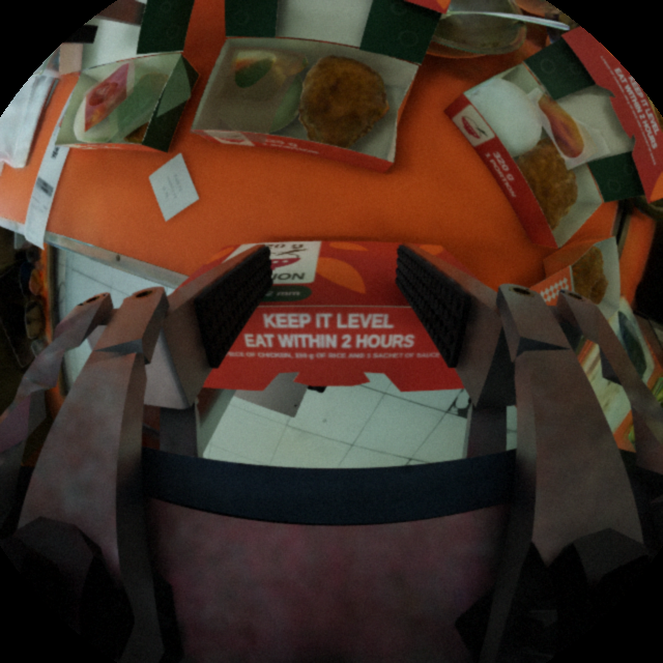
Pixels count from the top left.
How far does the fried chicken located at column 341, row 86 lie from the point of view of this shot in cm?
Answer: 16.0
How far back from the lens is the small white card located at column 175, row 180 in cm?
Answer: 22.5
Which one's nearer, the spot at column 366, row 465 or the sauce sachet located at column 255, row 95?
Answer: sauce sachet located at column 255, row 95
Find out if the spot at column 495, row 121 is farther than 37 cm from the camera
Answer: No
